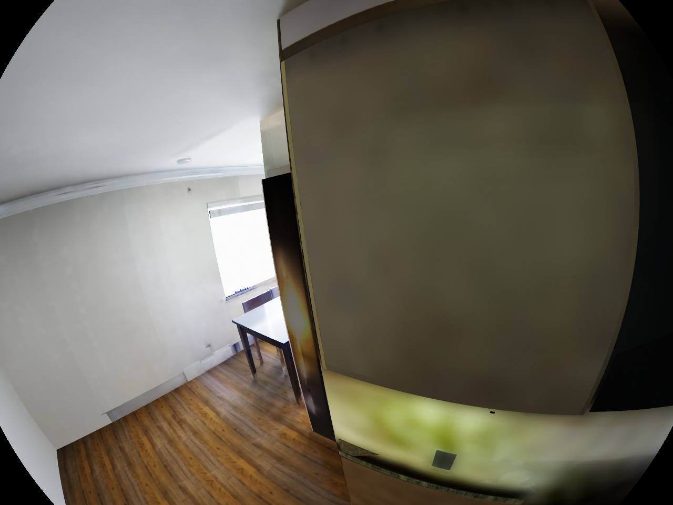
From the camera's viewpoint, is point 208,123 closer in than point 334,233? No.
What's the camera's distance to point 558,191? Around 31.7 centimeters.
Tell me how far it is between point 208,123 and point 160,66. Around 76.2 centimeters.
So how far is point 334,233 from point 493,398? Around 54.7 centimeters.
